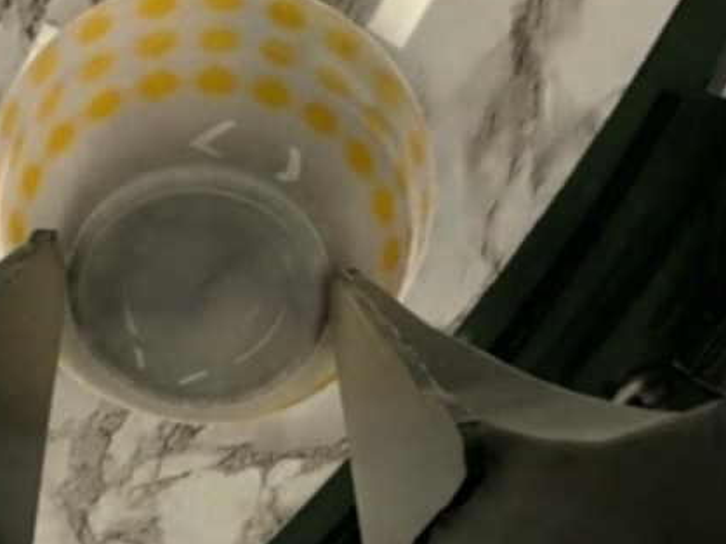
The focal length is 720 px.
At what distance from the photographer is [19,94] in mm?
157

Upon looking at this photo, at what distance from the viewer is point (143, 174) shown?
13.5cm

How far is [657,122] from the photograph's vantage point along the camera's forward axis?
0.246m

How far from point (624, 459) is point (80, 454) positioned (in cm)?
25.1

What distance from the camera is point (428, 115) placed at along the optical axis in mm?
225

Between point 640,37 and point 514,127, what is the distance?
0.056 metres

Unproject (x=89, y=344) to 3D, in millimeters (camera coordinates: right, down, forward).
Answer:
(-56, 16, 142)

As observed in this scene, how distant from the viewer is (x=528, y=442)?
64mm

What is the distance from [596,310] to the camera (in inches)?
10.48

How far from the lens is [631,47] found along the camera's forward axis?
22.9cm

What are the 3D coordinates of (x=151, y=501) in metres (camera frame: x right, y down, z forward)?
(-0.081, 0.094, 0.273)

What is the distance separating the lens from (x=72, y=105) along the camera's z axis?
138 mm

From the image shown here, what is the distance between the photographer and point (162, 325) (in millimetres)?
148

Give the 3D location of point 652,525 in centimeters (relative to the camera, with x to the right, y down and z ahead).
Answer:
(2.0, 1.7, 4.5)
